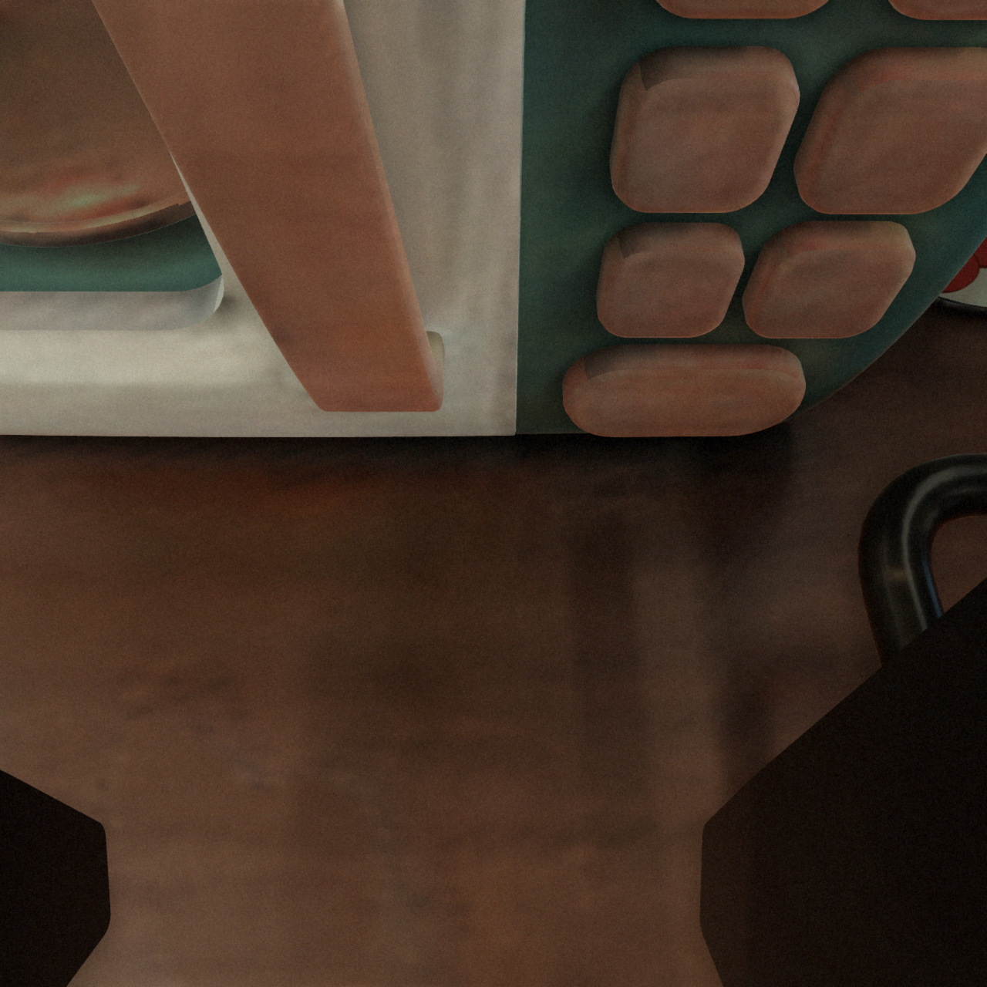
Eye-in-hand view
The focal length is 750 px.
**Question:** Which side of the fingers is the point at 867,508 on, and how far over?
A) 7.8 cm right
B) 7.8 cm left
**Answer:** A

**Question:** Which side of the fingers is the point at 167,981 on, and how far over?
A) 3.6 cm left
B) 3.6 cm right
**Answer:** A

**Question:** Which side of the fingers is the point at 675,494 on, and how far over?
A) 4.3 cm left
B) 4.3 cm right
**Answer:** B

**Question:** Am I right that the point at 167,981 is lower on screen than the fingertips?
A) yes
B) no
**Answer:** A

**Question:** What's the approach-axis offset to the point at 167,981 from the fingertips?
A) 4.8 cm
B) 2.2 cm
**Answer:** B

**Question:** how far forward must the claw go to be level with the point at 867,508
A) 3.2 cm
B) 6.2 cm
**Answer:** B

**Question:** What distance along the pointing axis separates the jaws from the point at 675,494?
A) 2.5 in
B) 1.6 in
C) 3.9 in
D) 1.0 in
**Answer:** A

